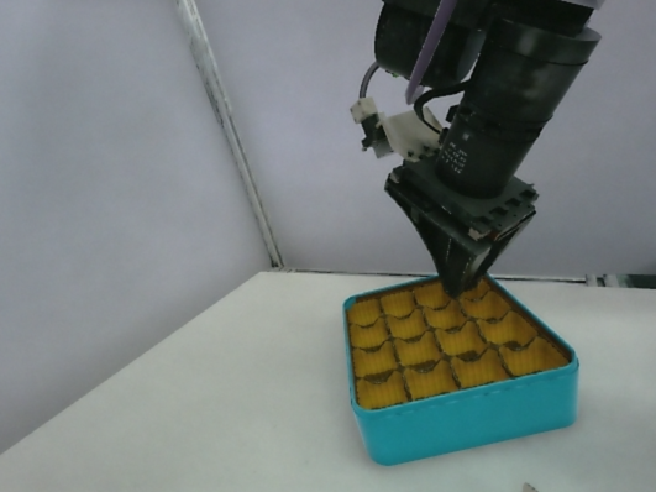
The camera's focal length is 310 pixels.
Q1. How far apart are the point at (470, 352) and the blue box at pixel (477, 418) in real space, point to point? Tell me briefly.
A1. Straight line: 3.7 in.

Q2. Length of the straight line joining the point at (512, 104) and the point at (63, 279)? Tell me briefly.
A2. About 24.2 in.

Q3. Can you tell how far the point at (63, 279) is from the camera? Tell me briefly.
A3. Close to 19.4 in.

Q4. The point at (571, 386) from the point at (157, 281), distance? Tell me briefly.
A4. Somewhere around 24.8 in.

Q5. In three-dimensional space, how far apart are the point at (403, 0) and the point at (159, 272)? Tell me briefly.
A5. They're about 23.3 in apart.

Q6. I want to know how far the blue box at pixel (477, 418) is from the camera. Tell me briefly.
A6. The blue box at pixel (477, 418) sits about 9.4 in away.

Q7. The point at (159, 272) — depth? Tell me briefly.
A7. I'd say 23.9 in.

